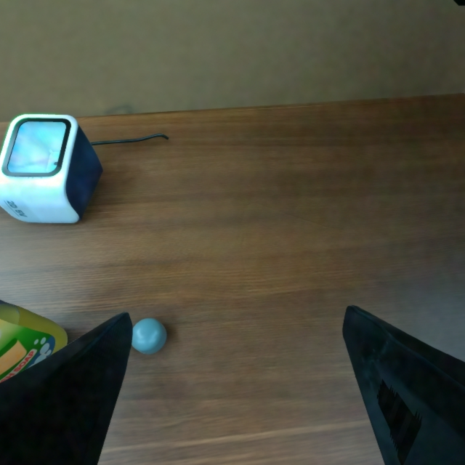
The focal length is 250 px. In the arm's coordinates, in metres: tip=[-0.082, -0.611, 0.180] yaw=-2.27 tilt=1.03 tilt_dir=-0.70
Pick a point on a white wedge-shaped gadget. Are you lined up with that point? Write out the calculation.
White wedge-shaped gadget: pixel (65, 174)
Where the gripper would land if lowered straight down: (242, 372)
Offset right in the picture: about -0.205 m
Offset up in the picture: about 0.211 m
Picture right, in the arm's axes = (cos(yaw), sin(yaw)) = (cos(-2.27), sin(-2.27)) = (-0.644, -0.765)
Picture up, in the arm's axes = (-sin(yaw), cos(yaw)) = (0.765, -0.644)
Move = offset right * picture right + offset up * picture up = -0.205 * (-0.644, -0.765) + 0.211 * (0.765, -0.644) = (0.293, 0.021) m
New position = tip + move = (-0.082, -0.611) + (0.293, 0.021) = (0.211, -0.590) m
Distance to move = sqrt(0.293^2 + 0.021^2) = 0.294 m
Lined up (within 0.02 m)? 0.294 >= 0.02, so no
